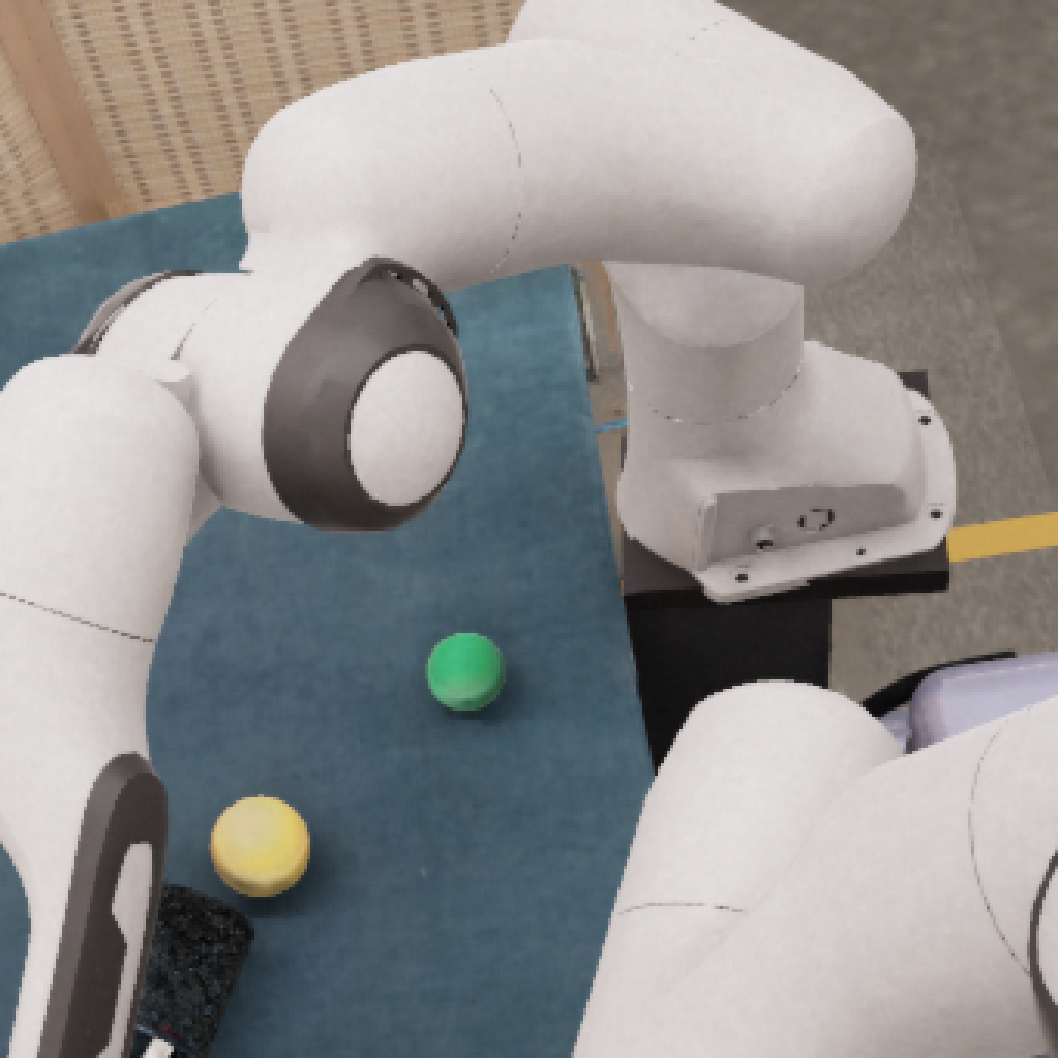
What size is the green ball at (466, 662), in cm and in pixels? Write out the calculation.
True size ≈ 5.2 cm
Edges: (466, 632), (466, 710)
Size in the image = 710 - 632 = 78 px
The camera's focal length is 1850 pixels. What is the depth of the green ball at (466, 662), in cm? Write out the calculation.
Distance from the camera = focal length · true size / size in the image = 1850 · 5.2 / 78 = 123.3 cm
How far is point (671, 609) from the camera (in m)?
1.300
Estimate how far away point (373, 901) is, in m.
1.215
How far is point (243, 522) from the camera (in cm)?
140.1
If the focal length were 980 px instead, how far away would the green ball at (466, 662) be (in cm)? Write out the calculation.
Distance from the camera = focal length · true size / size in the image = 980 · 5.2 / 78 = 65.3 cm
